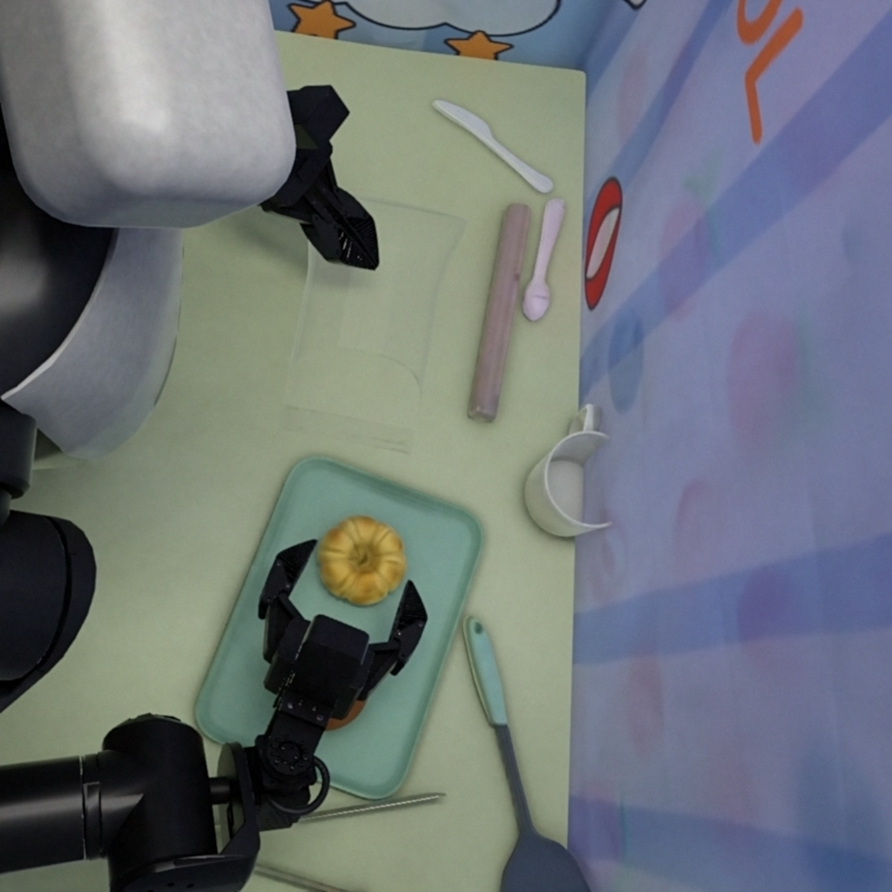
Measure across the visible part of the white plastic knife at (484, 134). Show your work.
Real size ≈ 16.7 cm
Edge pixels: (441, 100), (551, 188)
Size in the image = √((551 - 441)² + (188 - 100)²) = 141 px
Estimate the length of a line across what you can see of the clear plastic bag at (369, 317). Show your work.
Real size ≈ 26.8 cm
Edge pixels: (343, 441), (395, 200)
Size in the image = √((395 - 343)² + (441 - 200)²) = 247 px
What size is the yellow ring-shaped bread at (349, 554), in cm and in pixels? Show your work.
Real size ≈ 9.1 cm
Edge pixels: (320, 542), (403, 577)
Size in the image = √((403 - 320)² + (577 - 542)²) = 90 px
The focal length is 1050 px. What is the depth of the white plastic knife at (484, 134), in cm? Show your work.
Depth = focal length × real size / size in the image = 1050 × 16.7 / 141 = 124.4 cm
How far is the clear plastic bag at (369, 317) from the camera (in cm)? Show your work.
Depth = focal length × real size / size in the image = 1050 × 26.8 / 247 = 113.9 cm
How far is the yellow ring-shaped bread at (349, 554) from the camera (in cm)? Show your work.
Depth = focal length × real size / size in the image = 1050 × 9.1 / 90 = 106.2 cm
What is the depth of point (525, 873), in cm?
104.5
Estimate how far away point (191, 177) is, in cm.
41.3
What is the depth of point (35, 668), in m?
0.531
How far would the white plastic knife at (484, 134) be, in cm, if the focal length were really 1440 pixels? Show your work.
Depth = focal length × real size / size in the image = 1440 × 16.7 / 141 = 170.6 cm
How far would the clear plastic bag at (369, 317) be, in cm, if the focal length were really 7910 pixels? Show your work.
Depth = focal length × real size / size in the image = 7910 × 26.8 / 247 = 858.3 cm
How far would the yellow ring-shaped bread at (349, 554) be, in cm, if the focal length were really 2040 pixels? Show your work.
Depth = focal length × real size / size in the image = 2040 × 9.1 / 90 = 206.3 cm
